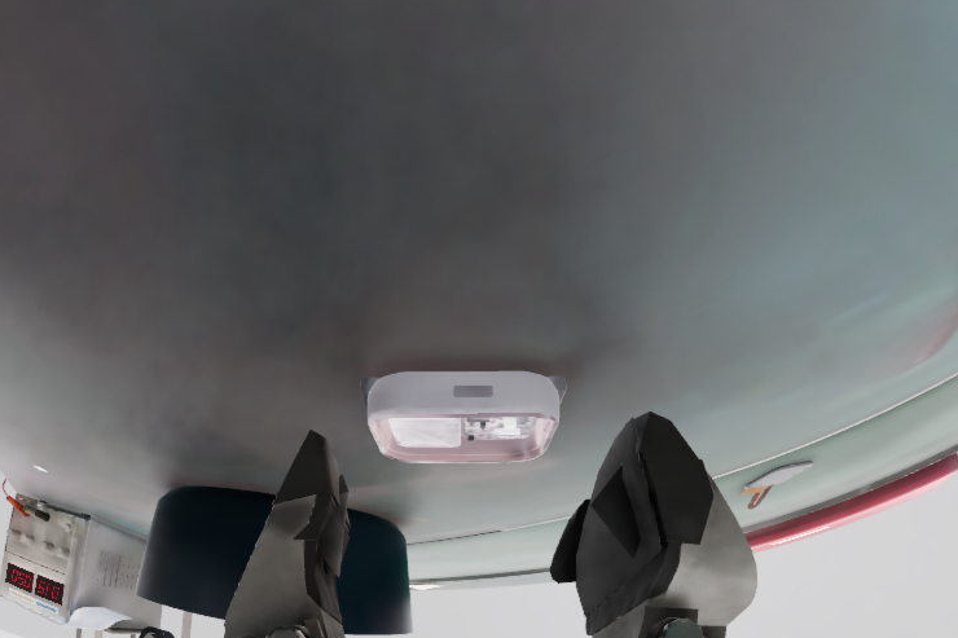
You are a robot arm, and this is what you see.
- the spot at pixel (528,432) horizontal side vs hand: right
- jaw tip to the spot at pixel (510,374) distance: 0.02 meters
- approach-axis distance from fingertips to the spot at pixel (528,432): 0.01 meters
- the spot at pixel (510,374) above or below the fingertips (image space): above
